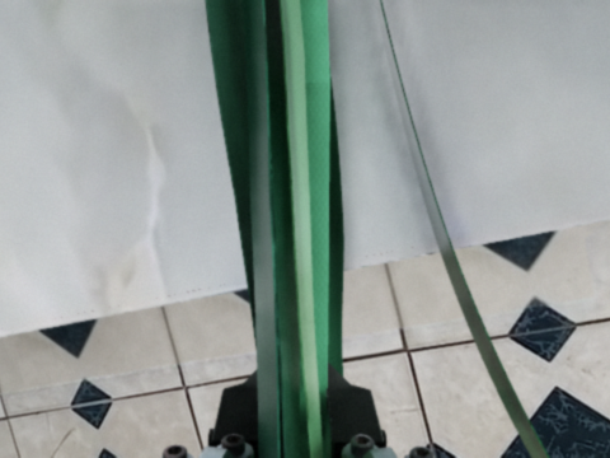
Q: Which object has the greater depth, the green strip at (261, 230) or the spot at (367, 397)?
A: spot at (367, 397)
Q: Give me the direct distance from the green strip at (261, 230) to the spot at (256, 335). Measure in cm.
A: 2.5
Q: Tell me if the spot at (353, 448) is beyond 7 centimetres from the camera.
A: yes
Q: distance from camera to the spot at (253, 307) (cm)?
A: 14.4
